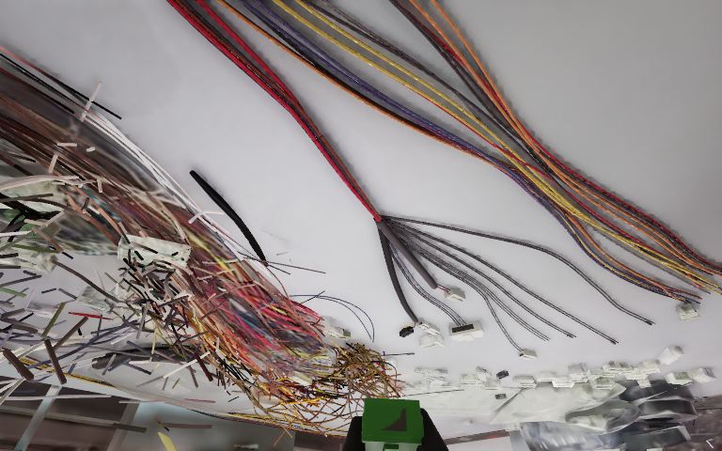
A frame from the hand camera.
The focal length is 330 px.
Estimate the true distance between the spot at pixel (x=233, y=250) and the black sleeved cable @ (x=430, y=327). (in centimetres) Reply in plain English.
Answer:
In the real scene, the spot at pixel (x=233, y=250) and the black sleeved cable @ (x=430, y=327) are separated by 23.1 cm, point to point.
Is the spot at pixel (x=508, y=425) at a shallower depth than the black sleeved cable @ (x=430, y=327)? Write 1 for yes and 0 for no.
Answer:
0
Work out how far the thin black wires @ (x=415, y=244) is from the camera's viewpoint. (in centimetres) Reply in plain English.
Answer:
The thin black wires @ (x=415, y=244) appears at a camera distance of 25.2 cm.
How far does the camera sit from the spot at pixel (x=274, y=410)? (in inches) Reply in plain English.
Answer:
The spot at pixel (x=274, y=410) is at a depth of 15.0 in.
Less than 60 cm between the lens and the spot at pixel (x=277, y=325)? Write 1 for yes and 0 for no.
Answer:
1
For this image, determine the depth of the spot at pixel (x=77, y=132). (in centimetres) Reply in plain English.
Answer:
The range from the camera to the spot at pixel (x=77, y=132) is 17.5 cm.
